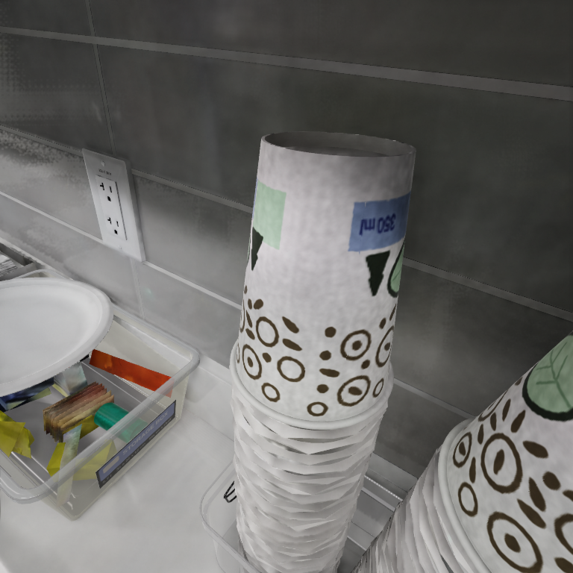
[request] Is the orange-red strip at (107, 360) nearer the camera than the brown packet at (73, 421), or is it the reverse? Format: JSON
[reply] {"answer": "brown packet"}
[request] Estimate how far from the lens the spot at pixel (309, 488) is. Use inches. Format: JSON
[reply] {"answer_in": 7.1}
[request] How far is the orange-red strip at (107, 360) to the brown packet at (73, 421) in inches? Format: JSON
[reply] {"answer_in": 4.2}
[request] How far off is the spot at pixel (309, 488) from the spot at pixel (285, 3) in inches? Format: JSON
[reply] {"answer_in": 10.7}
